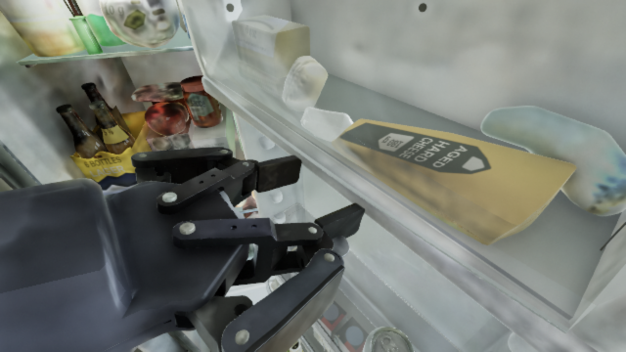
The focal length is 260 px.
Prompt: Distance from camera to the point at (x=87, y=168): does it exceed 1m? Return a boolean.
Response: False

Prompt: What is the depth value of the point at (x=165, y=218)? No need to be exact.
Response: 0.12m

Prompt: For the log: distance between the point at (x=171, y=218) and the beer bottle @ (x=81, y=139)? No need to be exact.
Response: 0.63m

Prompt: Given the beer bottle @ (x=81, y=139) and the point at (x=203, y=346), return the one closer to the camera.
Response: The beer bottle @ (x=81, y=139)

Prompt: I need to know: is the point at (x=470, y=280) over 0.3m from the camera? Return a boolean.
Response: False

